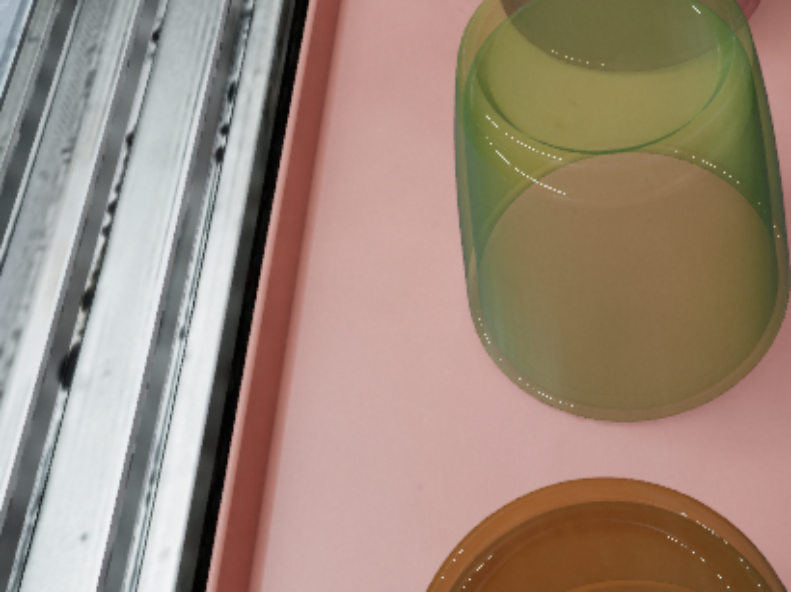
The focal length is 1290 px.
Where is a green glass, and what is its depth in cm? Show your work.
Pixel: (612, 122)
Endpoints: (457, 201), (779, 165)
Apparent span = √((779 − 457)² + (201 − 165)²) = 324 px
Real span ≈ 7.1 cm
Depth = focal length × real span ÷ apparent span = 1290 × 7.1 ÷ 324 = 28.3 cm
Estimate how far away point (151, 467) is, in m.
0.340
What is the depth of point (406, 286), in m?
0.347
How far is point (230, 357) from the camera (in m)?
0.355
